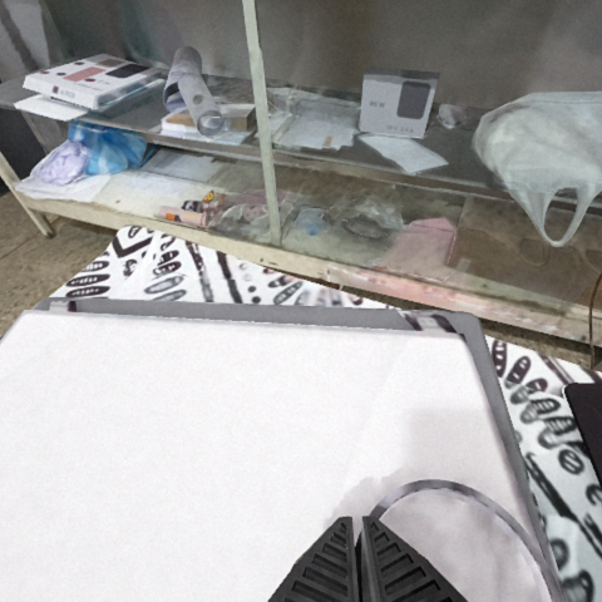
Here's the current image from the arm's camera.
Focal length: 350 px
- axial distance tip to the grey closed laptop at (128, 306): 14.9 centimetres
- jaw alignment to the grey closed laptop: 15.4 centimetres left, 6.8 centimetres up
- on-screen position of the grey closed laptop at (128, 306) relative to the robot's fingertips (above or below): above
